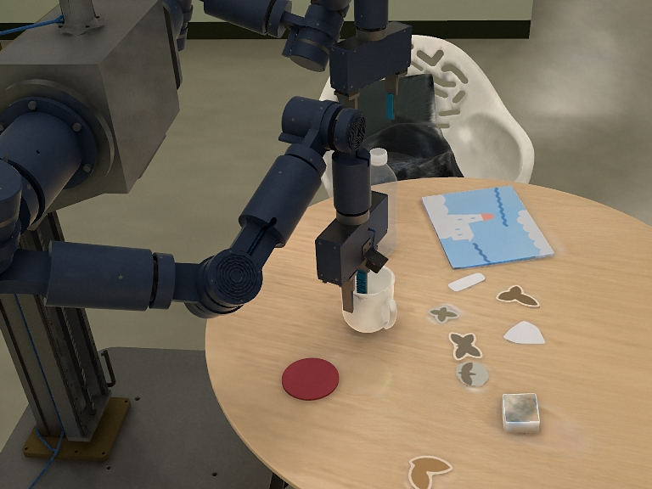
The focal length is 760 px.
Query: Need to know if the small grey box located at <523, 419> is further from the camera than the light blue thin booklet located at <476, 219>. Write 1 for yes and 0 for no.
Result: 0
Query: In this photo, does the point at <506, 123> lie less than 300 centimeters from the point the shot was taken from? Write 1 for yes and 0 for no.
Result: 1
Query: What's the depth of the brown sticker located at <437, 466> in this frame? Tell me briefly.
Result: I'd estimate 108 centimeters.
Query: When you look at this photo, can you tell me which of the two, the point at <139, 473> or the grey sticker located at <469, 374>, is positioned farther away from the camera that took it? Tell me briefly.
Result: It would be the point at <139, 473>.
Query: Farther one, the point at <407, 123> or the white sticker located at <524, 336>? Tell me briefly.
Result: I'd go with the point at <407, 123>.
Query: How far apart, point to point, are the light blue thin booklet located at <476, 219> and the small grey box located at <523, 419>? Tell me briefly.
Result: Somewhere around 57 centimeters.
